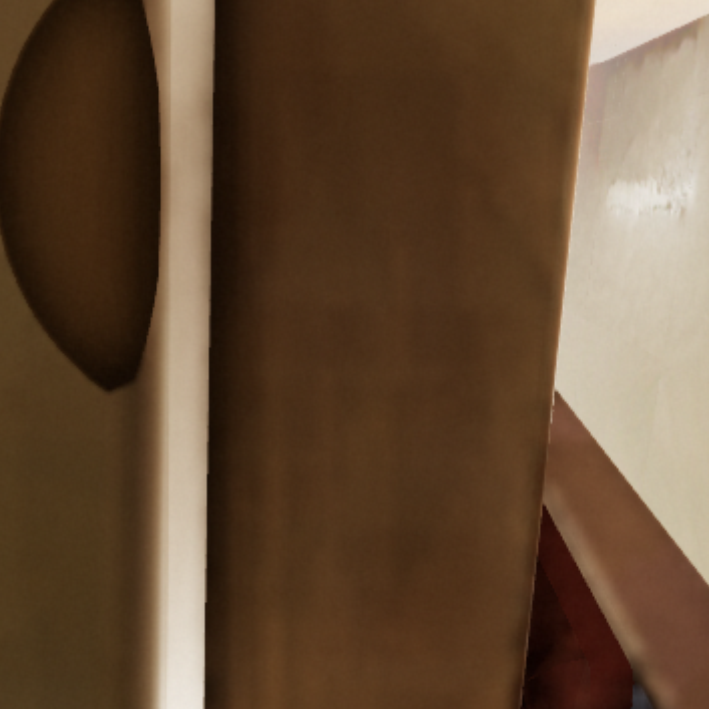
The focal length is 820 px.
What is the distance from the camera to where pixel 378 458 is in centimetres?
3.8

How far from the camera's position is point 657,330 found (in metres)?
1.114

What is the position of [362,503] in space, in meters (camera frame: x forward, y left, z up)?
(0.039, 0.000, -0.007)

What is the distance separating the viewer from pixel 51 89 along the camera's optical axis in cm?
3.3

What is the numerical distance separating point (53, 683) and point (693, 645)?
0.106 feet

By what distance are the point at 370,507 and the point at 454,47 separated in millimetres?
21

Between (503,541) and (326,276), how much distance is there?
0.60 inches

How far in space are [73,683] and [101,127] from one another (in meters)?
0.024

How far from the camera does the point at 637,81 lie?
124.6cm

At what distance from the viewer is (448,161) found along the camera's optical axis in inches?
1.41

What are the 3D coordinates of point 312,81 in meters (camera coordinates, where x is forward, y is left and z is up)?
(0.035, 0.002, 0.011)

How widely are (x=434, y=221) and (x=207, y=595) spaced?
0.020 metres

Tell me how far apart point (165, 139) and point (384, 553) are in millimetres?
27

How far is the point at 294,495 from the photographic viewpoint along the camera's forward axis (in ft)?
0.125

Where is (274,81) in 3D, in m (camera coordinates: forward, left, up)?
(0.034, 0.003, 0.011)

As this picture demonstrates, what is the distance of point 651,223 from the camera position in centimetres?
115.8

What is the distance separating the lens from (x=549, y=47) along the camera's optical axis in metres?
0.035

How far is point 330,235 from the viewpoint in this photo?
3.6cm
